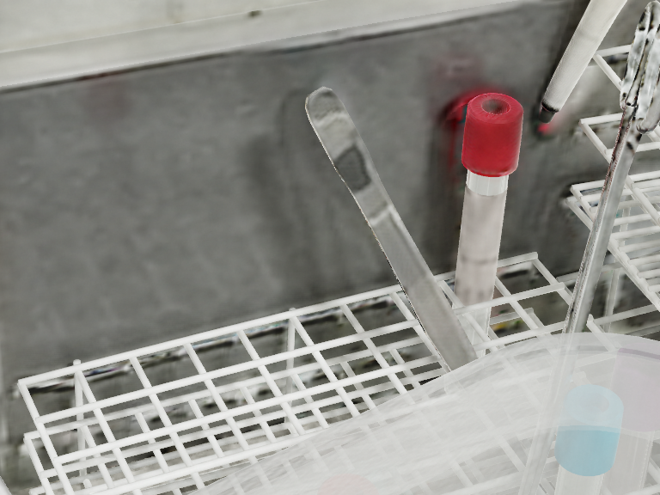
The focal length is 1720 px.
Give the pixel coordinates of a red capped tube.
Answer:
(485, 227)

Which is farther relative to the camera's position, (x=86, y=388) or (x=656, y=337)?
(x=656, y=337)

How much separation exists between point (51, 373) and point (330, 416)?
0.337 ft

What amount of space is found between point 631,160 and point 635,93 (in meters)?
0.019

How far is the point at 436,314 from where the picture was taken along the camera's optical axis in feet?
1.586

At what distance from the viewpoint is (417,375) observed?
1.771ft

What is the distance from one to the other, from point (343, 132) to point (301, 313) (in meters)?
0.088

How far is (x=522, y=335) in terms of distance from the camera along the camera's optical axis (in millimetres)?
522

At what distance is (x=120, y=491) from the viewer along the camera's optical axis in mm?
464

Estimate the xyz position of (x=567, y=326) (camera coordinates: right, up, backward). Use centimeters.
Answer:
(6.3, -2.1, -45.8)

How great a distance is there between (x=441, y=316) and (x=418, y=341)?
0.072 metres

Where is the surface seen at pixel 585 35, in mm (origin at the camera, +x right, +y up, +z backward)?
(74, 61, -500)

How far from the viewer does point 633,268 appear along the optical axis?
0.511 m

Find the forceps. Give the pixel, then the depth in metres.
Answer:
(377, 207), 0.467 metres

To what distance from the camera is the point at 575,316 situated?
454 millimetres

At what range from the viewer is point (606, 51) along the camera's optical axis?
0.512 m

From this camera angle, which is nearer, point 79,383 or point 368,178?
point 368,178

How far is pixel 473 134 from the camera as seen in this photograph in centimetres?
49.8

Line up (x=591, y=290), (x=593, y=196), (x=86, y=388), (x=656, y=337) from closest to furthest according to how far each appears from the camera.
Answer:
(x=591, y=290)
(x=86, y=388)
(x=593, y=196)
(x=656, y=337)

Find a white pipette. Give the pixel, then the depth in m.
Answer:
[593, 30], 0.498 m

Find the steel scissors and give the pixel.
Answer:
(647, 77)

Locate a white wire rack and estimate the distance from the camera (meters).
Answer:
[249, 449], 0.477 meters
